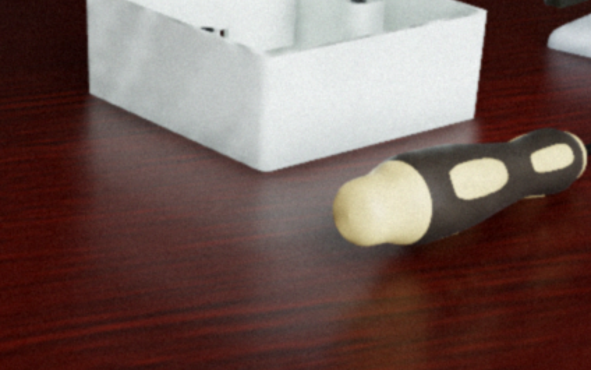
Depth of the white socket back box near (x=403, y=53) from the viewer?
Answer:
Approximately 0.539 metres.
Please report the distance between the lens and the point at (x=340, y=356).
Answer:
Approximately 0.412 metres.
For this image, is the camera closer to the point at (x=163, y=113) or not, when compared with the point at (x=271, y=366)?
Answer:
No.
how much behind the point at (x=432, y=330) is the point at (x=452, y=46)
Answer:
Approximately 0.125 metres.
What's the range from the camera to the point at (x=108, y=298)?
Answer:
Approximately 0.435 metres.
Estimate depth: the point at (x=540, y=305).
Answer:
Approximately 0.443 metres.
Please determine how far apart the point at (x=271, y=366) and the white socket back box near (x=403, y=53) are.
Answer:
Approximately 0.158 metres.
